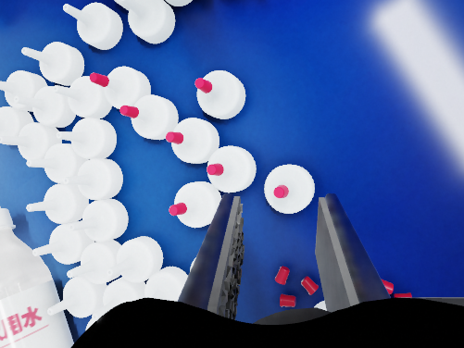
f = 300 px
Measure how far the bare white cap @ [149, 6] is from the gripper's fingertips. 201mm
How much should the claw move across and up or down to aim at the red-tipped white cap @ [129, 85]? left: 111mm / up: 31mm
How far ahead, along the approach direction, is the white spout cap @ [94, 31] from the gripper fingers? 165mm
